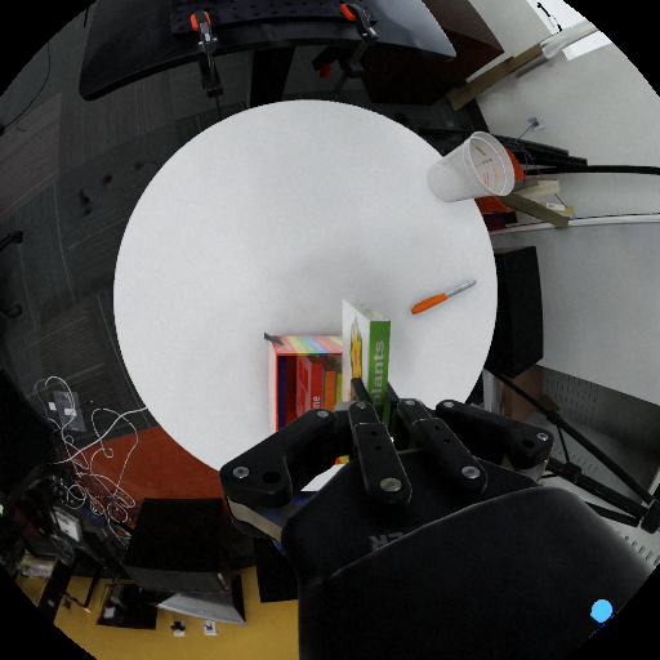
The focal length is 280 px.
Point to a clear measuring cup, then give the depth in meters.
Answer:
[493,164], 0.307 meters

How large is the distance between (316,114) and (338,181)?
4.40 inches

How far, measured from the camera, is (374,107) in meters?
1.03

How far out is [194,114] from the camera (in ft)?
2.70

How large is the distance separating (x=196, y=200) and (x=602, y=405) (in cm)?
184.3

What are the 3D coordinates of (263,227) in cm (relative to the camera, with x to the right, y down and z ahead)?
(-8.1, -12.6, 31.9)

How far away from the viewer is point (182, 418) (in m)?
0.33

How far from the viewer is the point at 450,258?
399 mm

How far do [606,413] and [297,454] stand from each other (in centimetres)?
175.5

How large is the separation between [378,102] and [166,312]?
136.3 centimetres

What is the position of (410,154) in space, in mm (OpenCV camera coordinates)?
(123, -269, 354)

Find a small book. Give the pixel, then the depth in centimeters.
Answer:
(369, 335), 13.7 centimeters

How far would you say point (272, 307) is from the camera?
338 millimetres

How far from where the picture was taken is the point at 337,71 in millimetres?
942

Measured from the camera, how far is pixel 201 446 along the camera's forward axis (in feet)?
1.11

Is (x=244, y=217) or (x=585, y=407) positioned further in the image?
(x=585, y=407)

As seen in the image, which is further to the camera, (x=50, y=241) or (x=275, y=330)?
(x=50, y=241)

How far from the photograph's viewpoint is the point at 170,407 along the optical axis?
0.32m

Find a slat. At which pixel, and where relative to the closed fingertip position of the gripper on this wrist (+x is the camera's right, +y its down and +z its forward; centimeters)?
[531, 205], offset (71.6, -49.5, 59.1)
